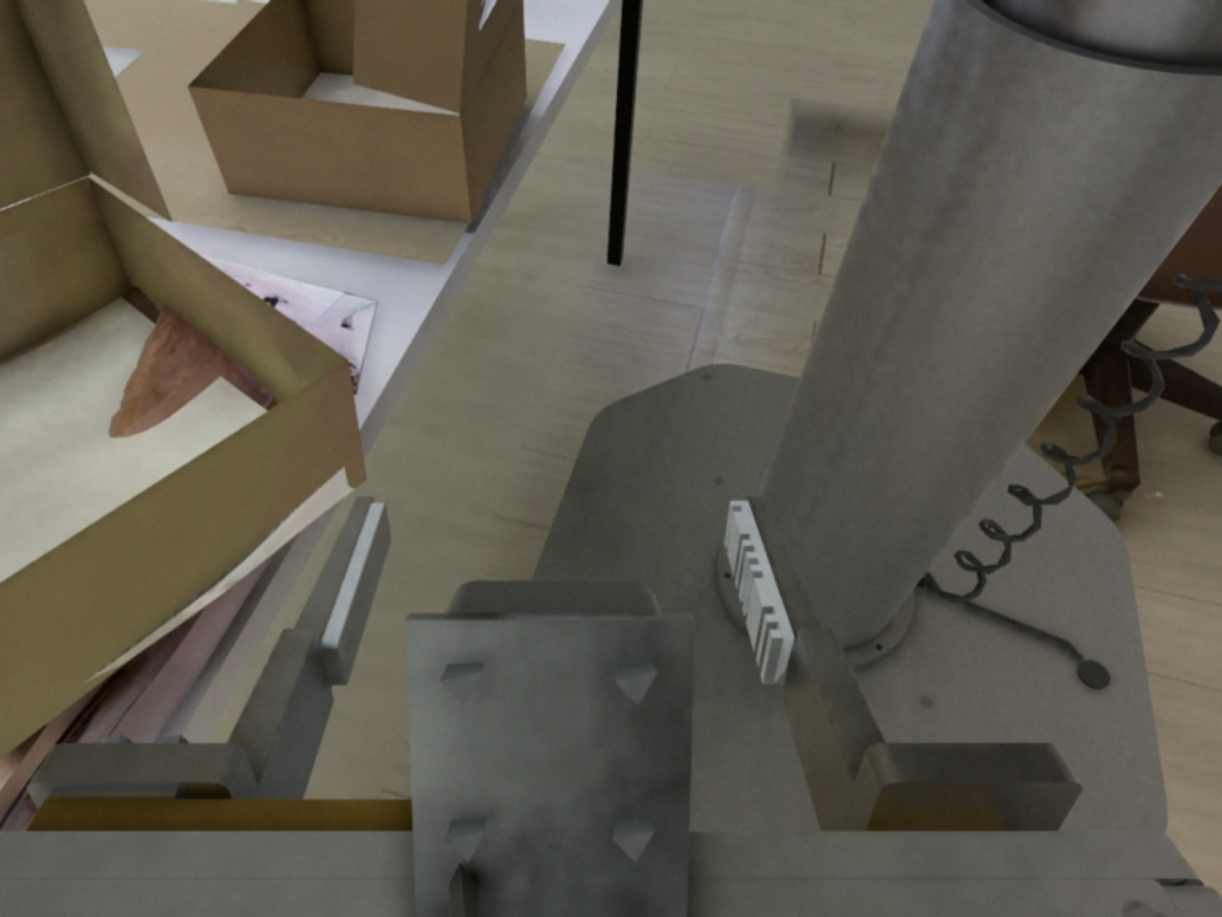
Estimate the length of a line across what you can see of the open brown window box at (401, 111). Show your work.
Physical size ≈ 20.3 cm
Endpoints: (197, 111), (520, 111)
Apparent size = 520 - 197 = 323 px
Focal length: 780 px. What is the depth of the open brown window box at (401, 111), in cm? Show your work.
Depth = focal length · physical size / apparent size = 780 · 20.3 / 323 = 49.0 cm
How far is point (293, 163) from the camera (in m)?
0.466
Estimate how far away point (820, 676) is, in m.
0.125
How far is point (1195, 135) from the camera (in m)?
0.324
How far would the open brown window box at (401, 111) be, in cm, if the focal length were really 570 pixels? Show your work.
Depth = focal length · physical size / apparent size = 570 · 20.3 / 323 = 35.8 cm
